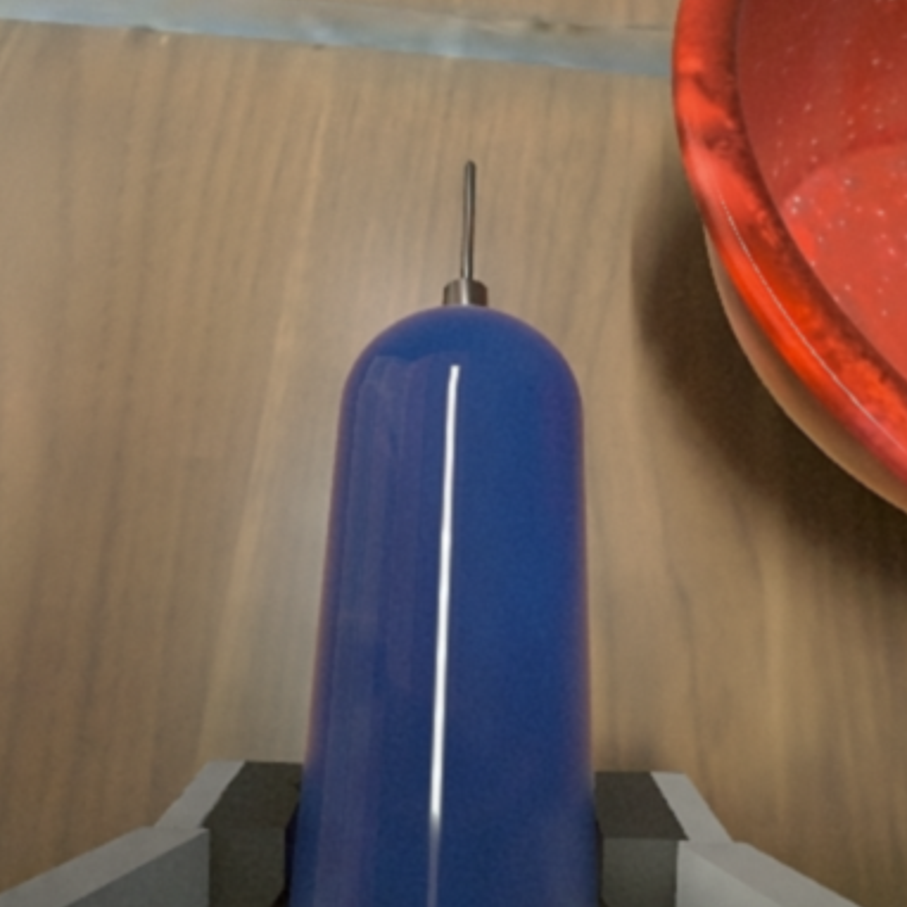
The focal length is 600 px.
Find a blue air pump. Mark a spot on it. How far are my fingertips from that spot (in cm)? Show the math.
Where the fingertips would meet: at (447, 809), depth ≈ 8.5 cm
Blue air pump: at (411, 808), depth ≈ 5.8 cm
Forward = object depth - fingertip depth = 5.8 - 8.5 = -2.7 cm
Right of the fingertips ≈ -0.3 cm
Down from the fingertips ≈ -1.6 cm
Total distance = √(forward² + right² + down²) = √((-2.7)² + (-0.3)² + (-1.6)²) = 3.2 cm
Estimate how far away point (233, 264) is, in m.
0.139
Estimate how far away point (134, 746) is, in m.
0.109
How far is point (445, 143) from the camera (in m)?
0.150
